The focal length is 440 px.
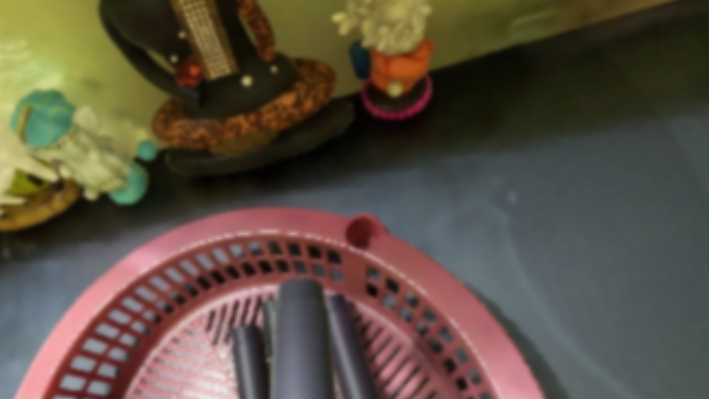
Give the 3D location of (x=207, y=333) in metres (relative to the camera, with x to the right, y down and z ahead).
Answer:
(-0.112, 0.100, 0.298)

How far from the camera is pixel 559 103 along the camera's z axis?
0.372m

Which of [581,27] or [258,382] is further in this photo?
[581,27]

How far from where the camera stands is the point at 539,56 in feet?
1.295

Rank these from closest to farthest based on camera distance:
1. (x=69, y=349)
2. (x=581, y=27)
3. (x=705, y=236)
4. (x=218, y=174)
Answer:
(x=69, y=349), (x=705, y=236), (x=218, y=174), (x=581, y=27)

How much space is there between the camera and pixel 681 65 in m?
0.377

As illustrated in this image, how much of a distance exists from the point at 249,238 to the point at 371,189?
119 millimetres

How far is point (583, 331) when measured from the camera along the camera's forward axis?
0.952 ft

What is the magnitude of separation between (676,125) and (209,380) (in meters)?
0.373

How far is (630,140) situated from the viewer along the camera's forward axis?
35.1 centimetres

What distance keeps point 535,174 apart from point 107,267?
0.346 metres

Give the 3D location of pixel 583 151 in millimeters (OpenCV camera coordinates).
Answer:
(156, -30, 350)

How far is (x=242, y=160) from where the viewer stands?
35.6 cm

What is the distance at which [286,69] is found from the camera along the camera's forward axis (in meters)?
0.324

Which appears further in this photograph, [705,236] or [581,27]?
[581,27]

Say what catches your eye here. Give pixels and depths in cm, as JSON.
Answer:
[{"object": "white cow statue", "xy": [25, 189], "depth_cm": 34.3}, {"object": "black seated statue", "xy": [262, 89], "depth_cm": 31.9}]

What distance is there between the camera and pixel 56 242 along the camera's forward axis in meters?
0.354

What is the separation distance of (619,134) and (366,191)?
0.596ft
